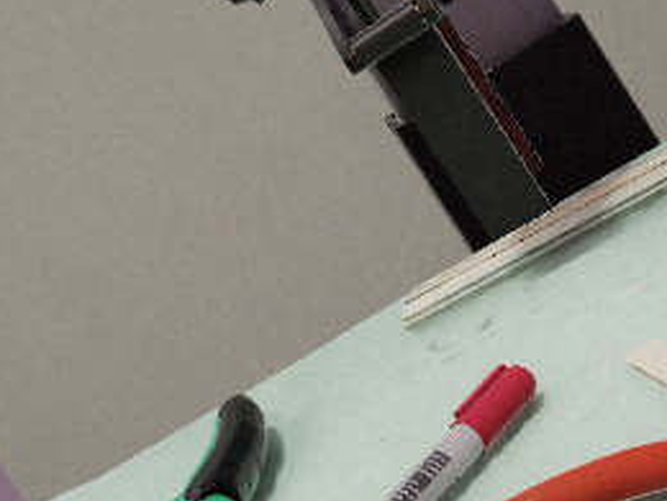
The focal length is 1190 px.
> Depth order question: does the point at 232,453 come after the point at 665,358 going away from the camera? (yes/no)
Yes
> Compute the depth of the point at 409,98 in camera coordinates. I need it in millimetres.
407 mm from the camera.
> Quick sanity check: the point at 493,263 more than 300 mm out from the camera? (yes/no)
Yes
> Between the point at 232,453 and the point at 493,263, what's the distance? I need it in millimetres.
Straight line: 132 mm.
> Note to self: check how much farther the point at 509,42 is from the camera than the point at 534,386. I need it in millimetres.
My estimate is 576 mm.
